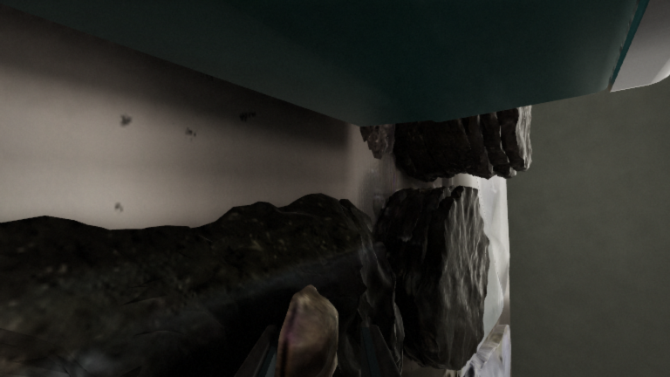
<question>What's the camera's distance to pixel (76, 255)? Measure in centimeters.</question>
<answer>I'd say 10.4 centimeters.</answer>
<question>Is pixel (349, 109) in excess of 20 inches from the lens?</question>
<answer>no</answer>
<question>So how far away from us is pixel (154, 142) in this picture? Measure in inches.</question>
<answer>Roughly 5.3 inches.</answer>
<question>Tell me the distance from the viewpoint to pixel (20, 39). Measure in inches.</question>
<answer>About 4.0 inches from the camera.</answer>
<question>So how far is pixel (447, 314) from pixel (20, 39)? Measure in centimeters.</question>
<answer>Roughly 30.8 centimeters in a straight line.</answer>
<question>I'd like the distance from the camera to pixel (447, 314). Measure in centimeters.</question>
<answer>About 24.3 centimeters from the camera.</answer>
